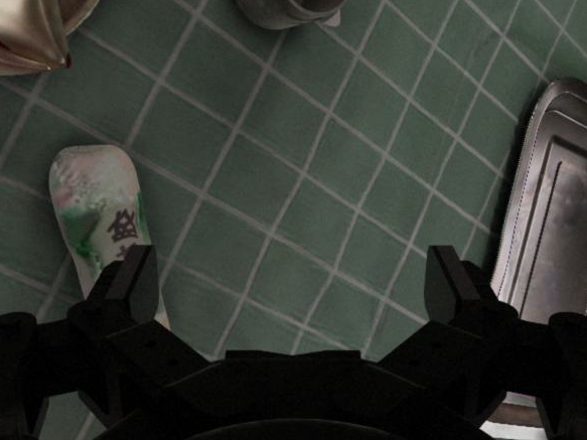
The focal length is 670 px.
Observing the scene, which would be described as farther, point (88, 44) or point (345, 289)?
point (345, 289)

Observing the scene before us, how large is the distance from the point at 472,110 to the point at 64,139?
0.866 ft

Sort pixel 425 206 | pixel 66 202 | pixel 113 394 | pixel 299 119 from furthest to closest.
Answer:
pixel 425 206 > pixel 299 119 > pixel 66 202 > pixel 113 394

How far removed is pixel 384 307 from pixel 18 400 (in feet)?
0.993

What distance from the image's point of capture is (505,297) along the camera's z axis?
48.2 cm

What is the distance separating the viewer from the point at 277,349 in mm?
386

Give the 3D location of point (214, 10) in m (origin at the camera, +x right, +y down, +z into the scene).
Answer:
(-0.040, -0.106, 0.340)

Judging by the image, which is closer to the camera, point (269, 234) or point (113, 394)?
point (113, 394)

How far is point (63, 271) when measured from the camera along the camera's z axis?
315 millimetres

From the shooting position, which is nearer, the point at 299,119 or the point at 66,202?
the point at 66,202

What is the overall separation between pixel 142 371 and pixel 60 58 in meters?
0.160

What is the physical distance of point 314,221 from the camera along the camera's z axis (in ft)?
1.270

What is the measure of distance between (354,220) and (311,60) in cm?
9.7

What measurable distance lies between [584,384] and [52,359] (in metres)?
0.121

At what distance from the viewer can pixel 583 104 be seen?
0.482m

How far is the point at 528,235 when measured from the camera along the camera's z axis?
1.593 feet

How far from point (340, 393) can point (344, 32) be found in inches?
11.58

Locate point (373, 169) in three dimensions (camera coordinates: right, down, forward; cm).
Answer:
(4.8, -3.0, 40.6)

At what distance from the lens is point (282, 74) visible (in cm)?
36.6

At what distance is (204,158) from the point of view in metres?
0.348

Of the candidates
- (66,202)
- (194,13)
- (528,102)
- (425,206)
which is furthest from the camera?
(528,102)

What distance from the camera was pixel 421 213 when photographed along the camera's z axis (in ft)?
1.416

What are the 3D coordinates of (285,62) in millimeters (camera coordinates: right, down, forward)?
(-4, -86, 366)
